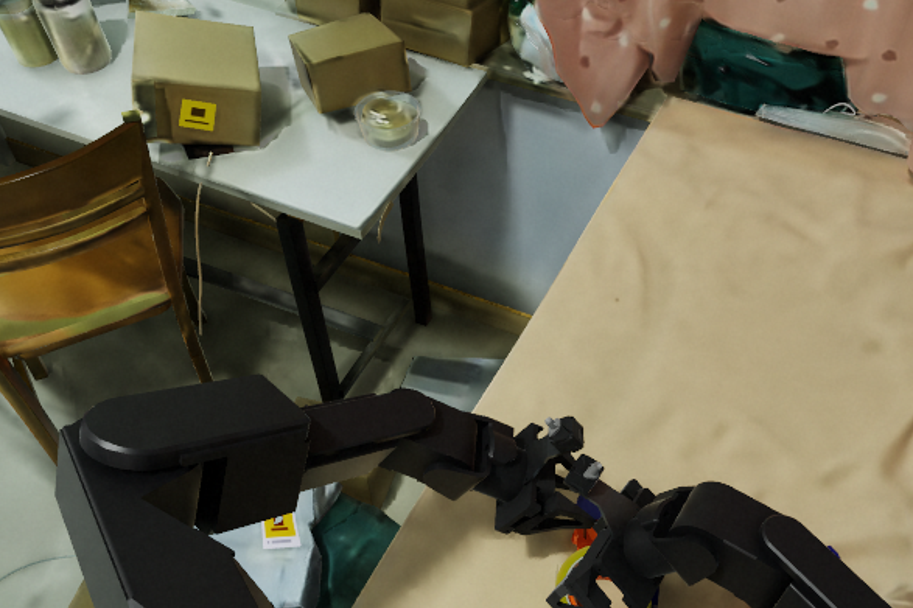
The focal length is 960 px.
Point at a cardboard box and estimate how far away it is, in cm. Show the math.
Pixel: (174, 83)
Opposite edges: (130, 76), (259, 80)
Span in the image = √((259 - 130)² + (80 - 76)²) = 129 px
True span ≈ 18.7 cm
Distance = focal length · true span / span in the image = 960 · 18.7 / 129 = 139.2 cm
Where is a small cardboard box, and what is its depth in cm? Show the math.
Pixel: (338, 52)
Opposite edges: (298, 74), (405, 47)
Span in the image = √((405 - 298)² + (74 - 47)²) = 110 px
True span ≈ 18.4 cm
Distance = focal length · true span / span in the image = 960 · 18.4 / 110 = 160.6 cm
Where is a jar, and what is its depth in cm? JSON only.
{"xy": [69, 11], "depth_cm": 158.4}
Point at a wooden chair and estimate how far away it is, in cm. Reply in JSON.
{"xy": [97, 234], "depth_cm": 143.5}
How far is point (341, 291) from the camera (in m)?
2.325
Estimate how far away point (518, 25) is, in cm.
164.2
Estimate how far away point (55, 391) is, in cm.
213.0
